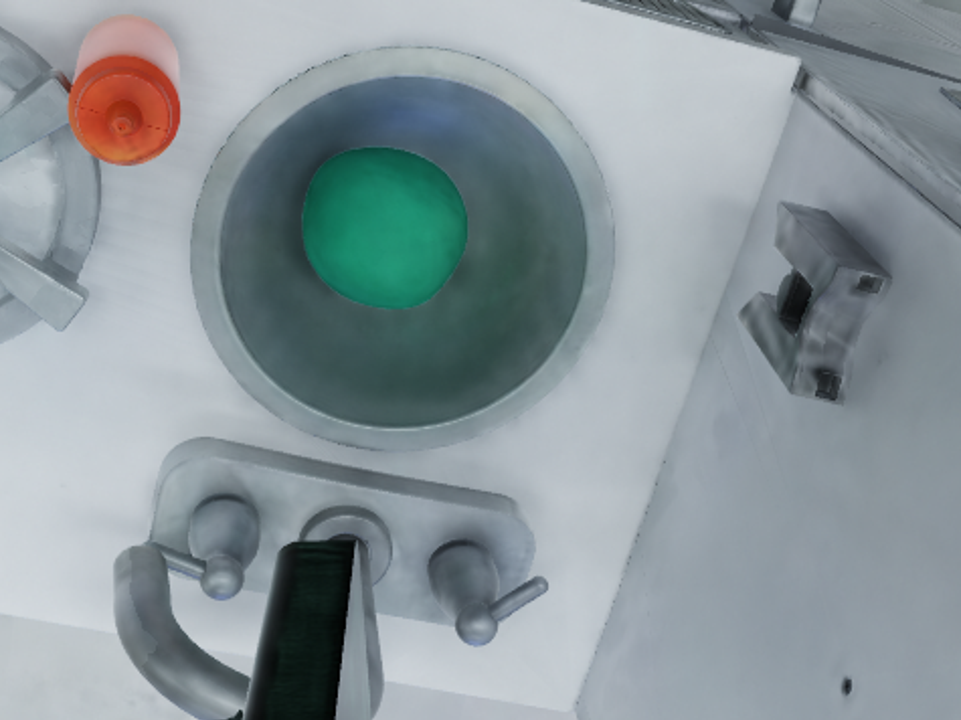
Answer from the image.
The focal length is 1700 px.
Q1. Compute the displacement from the fingertips to the faucet spout at pixel (150, 591) in the end-effector frame. In millimeters, please.
A1. left by 138, down by 192, forward by 356

Q2. If the gripper moves 600 mm in the direction it points, is it still short of the red ketchup bottle, or not?
A2. no

Q3. Work out how much the end effector should move sideways and vertically to point at pixel (860, 712). In millimeters, please.
A3. right by 84, down by 190

Q4. How far does the arm still need to advance before the fingertips are even with pixel (860, 712)? In millimeters, please.
A4. 279

Q5. Is the red ketchup bottle found on the right side of the jaws from the camera's view?
A5. no

